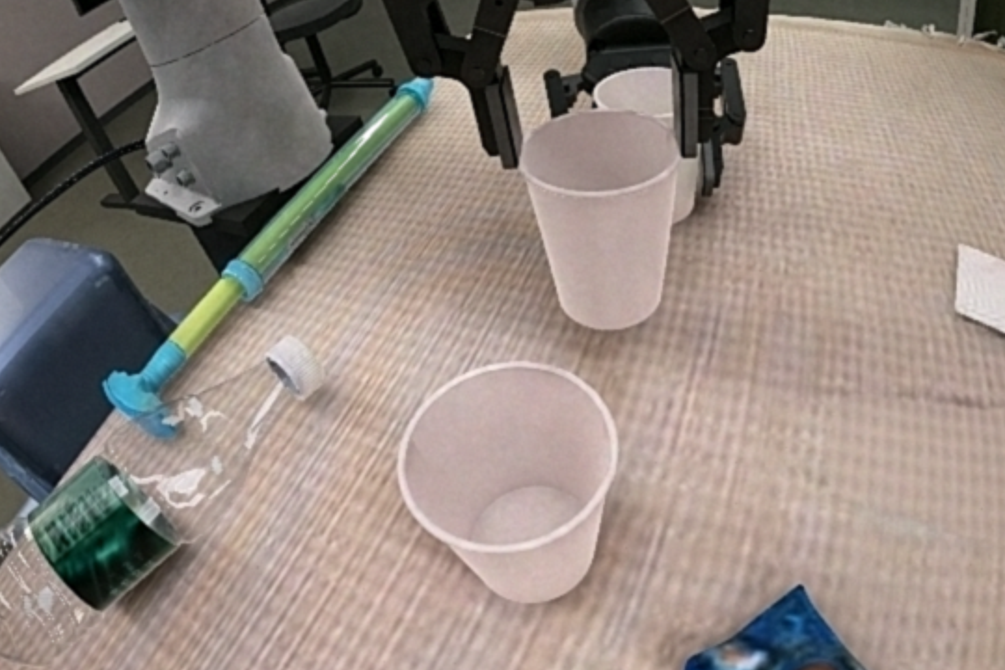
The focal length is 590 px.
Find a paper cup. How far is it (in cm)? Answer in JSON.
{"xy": [618, 244], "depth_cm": 21.7}
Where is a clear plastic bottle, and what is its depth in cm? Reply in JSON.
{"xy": [105, 512], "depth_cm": 21.9}
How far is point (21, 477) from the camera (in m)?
0.469
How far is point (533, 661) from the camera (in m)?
0.191
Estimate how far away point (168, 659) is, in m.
0.221
